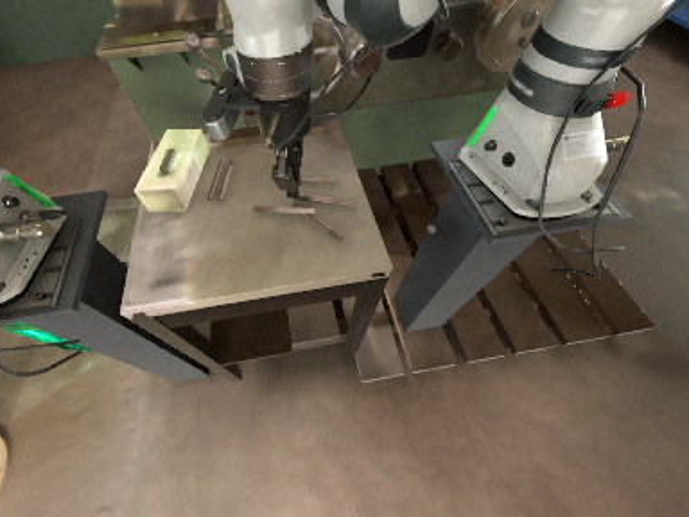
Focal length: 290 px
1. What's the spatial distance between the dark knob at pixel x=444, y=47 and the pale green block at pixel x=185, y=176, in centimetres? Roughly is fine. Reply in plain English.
The segment joining the dark knob at pixel x=444, y=47 and the pale green block at pixel x=185, y=176 has a length of 80 cm.
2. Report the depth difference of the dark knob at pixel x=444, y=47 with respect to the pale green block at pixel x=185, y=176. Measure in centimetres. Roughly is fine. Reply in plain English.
From the viewpoint, the dark knob at pixel x=444, y=47 is farther than the pale green block at pixel x=185, y=176 by approximately 33 cm.
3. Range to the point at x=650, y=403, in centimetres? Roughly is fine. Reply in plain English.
The camera is separated from the point at x=650, y=403 by 118 cm.
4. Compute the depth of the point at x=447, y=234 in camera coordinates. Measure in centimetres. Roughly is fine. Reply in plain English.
Looking through the camera, the point at x=447, y=234 is about 70 cm away.
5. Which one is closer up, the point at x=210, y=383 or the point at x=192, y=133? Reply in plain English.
Comparing the point at x=210, y=383 and the point at x=192, y=133, the smaller distance from the camera belongs to the point at x=192, y=133.
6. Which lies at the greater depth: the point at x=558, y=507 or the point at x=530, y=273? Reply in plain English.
Measured from the camera, the farther of the point at x=558, y=507 and the point at x=530, y=273 is the point at x=530, y=273.
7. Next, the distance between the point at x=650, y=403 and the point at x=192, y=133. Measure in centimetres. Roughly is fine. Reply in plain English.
The actual distance between the point at x=650, y=403 and the point at x=192, y=133 is close to 167 cm.
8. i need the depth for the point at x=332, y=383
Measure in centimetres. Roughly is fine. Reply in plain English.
The distance from the camera to the point at x=332, y=383 is 108 cm.
